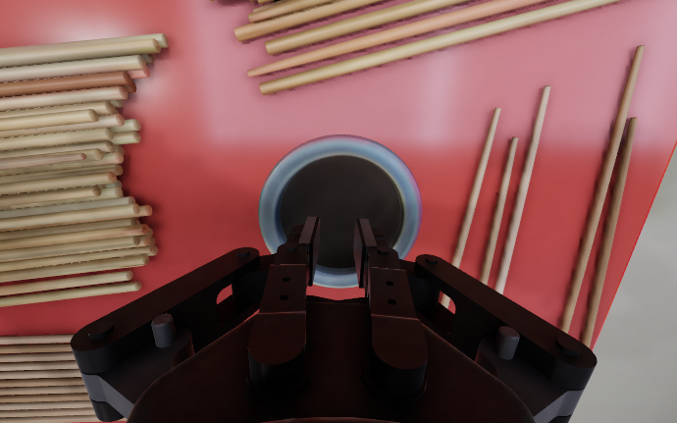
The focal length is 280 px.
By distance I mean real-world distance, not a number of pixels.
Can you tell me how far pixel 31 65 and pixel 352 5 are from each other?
0.639ft

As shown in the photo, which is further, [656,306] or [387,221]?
[656,306]

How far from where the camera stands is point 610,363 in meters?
1.29

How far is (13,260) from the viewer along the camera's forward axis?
20.9 centimetres

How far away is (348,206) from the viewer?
0.22m

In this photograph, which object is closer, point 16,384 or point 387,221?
point 387,221

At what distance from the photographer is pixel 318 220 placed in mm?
150

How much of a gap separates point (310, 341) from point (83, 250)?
8.50 inches

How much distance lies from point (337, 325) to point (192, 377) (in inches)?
1.40

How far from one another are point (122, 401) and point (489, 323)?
0.10 m

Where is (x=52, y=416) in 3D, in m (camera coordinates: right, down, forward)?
(-0.284, 0.204, 0.278)

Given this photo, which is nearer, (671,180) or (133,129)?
(133,129)

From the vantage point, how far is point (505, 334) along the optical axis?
0.07m

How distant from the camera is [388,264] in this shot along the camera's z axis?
107 mm

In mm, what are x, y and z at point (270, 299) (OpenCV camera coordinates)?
(-19, 24, 77)

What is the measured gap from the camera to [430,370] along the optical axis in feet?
0.21

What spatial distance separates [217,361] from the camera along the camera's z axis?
64 mm

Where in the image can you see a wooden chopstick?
[473,201]
